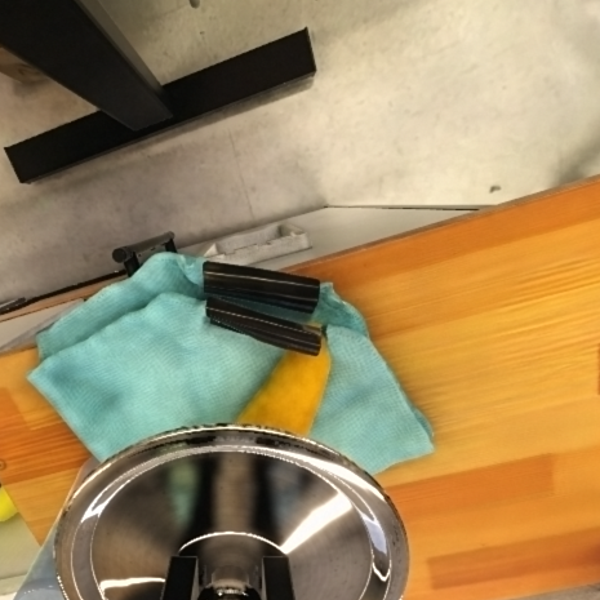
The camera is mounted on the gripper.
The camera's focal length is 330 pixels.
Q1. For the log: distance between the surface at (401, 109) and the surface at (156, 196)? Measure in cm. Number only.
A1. 51.2

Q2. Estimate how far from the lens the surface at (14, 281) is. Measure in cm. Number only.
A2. 62.8

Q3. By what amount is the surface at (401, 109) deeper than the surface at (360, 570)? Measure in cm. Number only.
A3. 59.5

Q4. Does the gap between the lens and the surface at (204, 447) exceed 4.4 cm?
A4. yes

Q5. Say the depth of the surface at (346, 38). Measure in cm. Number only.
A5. 64.0

